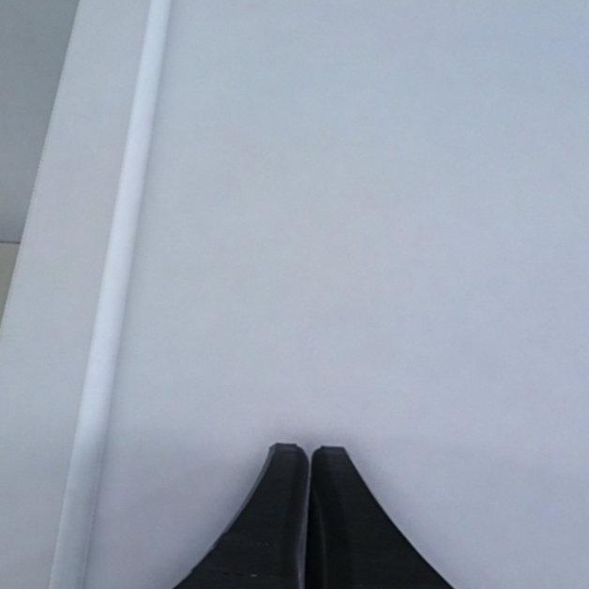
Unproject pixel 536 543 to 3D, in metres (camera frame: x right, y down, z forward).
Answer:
(0.043, 0.045, 0.118)

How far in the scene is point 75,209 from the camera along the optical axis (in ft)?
0.471

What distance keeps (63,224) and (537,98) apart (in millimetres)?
118

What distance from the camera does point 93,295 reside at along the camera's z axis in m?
0.134

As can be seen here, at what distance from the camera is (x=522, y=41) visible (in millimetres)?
177

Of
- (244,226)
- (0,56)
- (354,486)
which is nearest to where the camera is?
(354,486)

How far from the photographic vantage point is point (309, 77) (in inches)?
6.63

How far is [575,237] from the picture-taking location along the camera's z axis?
0.490 ft

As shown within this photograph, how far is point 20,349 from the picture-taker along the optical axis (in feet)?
0.421

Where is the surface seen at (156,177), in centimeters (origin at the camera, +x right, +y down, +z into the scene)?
(-3.1, -2.6, 15.2)

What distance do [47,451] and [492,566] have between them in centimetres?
8.2

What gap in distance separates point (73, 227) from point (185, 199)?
2.5 cm

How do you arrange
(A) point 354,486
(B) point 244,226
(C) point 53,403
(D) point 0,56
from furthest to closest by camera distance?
1. (D) point 0,56
2. (B) point 244,226
3. (C) point 53,403
4. (A) point 354,486

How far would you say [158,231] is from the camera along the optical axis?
0.146 m

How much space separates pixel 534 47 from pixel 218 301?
0.361 ft

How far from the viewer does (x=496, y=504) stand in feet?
0.398

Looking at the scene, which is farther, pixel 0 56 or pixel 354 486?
pixel 0 56

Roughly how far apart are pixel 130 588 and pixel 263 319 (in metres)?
0.055

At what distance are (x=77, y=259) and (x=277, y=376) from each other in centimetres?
4.8

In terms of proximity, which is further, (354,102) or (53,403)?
(354,102)

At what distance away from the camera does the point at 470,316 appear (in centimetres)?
13.9

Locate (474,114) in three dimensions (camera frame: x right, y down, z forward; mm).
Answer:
(44, -44, 165)

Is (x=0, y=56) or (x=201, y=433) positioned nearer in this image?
(x=201, y=433)
